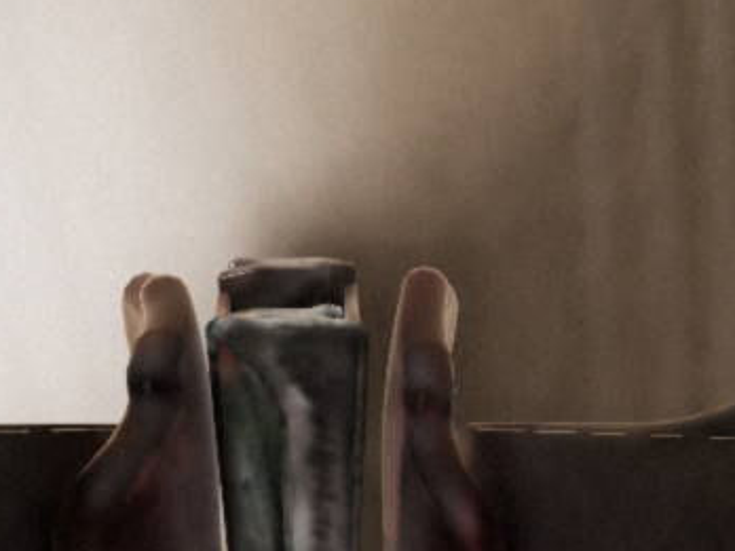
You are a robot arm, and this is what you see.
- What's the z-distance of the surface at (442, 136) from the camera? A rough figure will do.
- around 5 inches
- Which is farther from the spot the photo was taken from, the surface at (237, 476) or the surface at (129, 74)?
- the surface at (129, 74)
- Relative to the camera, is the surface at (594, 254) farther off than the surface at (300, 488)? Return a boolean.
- true
